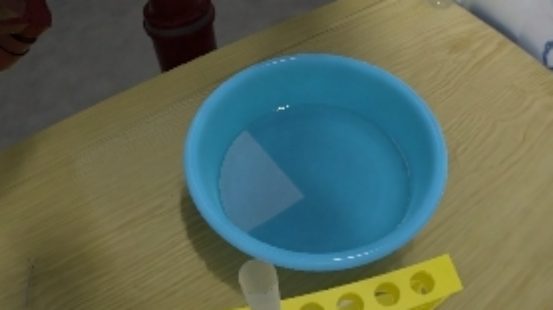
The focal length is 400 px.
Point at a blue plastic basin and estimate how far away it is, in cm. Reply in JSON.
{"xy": [263, 134], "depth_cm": 49.5}
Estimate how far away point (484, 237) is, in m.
0.402
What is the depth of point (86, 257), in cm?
39.9
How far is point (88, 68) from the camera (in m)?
1.759
